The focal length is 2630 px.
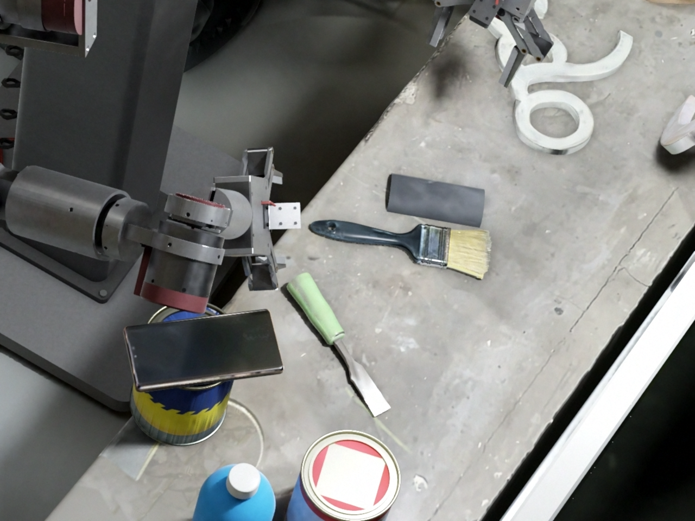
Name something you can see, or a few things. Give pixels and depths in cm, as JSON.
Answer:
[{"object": "dark blue handled paintbrush", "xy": [425, 249], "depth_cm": 310.6}, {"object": "black phone", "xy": [254, 342], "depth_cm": 284.8}, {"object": "dark grey curved sheet", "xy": [435, 193], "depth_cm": 314.5}, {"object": "green handled chisel", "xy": [370, 393], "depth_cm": 300.3}]

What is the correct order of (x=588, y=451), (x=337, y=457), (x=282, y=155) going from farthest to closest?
1. (x=282, y=155)
2. (x=337, y=457)
3. (x=588, y=451)

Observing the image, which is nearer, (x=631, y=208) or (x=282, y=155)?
(x=631, y=208)

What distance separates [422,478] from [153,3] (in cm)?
62.6

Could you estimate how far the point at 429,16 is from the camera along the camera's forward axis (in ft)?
13.03

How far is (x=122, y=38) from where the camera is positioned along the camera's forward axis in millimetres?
3088

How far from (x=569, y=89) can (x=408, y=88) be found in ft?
0.67

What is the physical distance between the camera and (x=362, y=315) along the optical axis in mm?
3064

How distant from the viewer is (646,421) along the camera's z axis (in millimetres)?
3890

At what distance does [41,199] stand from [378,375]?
0.57m

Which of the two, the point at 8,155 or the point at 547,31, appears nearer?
the point at 547,31

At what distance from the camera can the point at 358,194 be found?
3.15 meters

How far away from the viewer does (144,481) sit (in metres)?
2.91

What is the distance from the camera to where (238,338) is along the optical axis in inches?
112.10

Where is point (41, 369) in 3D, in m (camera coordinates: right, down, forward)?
(-0.415, 0.148, 3.566)

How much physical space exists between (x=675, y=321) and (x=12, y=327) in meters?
1.37

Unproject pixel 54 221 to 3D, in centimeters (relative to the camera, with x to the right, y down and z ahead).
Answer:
(-28.9, -3.8, 259.9)

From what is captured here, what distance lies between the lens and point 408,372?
3035mm
